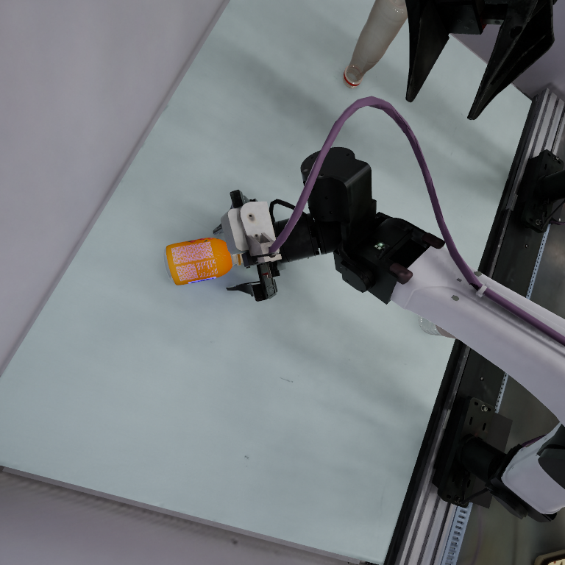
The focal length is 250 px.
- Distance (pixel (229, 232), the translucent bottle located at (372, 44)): 17.2 in
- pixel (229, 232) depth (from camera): 9.4 in
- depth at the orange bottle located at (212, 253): 14.3 in
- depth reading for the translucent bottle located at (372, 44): 16.2 in
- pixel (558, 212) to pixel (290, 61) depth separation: 4.8 in
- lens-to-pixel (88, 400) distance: 14.6 in
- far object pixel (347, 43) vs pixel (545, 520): Pixel (347, 43)
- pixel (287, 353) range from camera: 17.5 in
